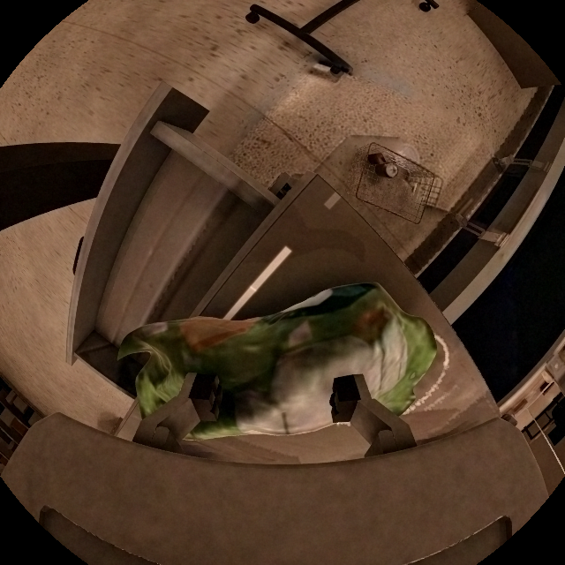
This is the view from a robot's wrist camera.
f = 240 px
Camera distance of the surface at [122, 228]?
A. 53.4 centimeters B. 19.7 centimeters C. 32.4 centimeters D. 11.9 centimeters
C.
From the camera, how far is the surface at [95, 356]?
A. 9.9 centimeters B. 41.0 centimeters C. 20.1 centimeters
B.
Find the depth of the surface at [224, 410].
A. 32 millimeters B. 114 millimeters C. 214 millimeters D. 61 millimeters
B.
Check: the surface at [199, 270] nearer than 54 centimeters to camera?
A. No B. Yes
B.
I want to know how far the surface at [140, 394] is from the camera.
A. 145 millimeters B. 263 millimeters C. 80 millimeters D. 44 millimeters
A.
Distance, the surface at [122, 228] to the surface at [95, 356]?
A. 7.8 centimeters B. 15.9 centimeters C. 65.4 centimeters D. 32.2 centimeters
D.
